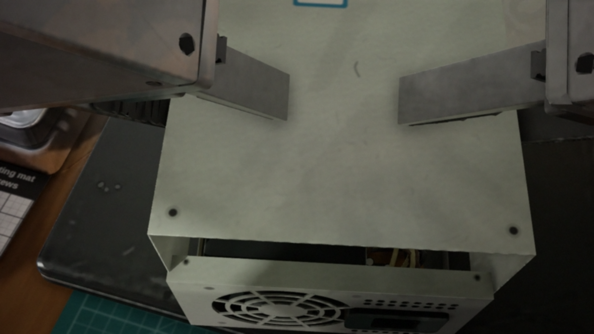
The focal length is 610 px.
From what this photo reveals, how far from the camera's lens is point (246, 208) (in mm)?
251

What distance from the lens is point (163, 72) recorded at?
5.44 inches

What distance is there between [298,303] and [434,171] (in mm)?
102

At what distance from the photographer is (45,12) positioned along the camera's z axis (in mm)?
114

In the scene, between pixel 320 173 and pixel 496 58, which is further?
pixel 320 173

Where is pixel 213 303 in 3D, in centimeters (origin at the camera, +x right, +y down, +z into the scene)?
(-4.5, 7.3, 32.7)

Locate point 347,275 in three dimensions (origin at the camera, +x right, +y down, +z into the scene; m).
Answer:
(0.024, 0.051, 0.290)

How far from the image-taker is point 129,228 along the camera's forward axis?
0.40 metres

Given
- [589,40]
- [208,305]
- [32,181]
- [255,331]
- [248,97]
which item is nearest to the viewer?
[589,40]

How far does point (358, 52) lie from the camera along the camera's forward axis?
11.38 inches

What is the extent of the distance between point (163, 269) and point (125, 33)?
10.76 inches

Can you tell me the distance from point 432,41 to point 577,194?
0.627 ft

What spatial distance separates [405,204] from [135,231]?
0.678ft

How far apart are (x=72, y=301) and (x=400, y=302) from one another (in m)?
0.21

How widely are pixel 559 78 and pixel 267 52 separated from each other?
0.16 meters

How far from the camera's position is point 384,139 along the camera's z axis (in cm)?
26.7

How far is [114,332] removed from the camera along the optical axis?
37.8cm

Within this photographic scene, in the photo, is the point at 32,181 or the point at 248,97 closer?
the point at 248,97

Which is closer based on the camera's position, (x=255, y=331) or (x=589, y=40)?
(x=589, y=40)

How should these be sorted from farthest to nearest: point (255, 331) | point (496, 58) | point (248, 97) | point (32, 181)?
point (32, 181) > point (255, 331) > point (248, 97) > point (496, 58)

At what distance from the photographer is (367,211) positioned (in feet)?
0.83

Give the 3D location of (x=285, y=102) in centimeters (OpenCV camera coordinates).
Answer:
(-0.5, -2.7, 25.7)

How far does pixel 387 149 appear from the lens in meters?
0.27
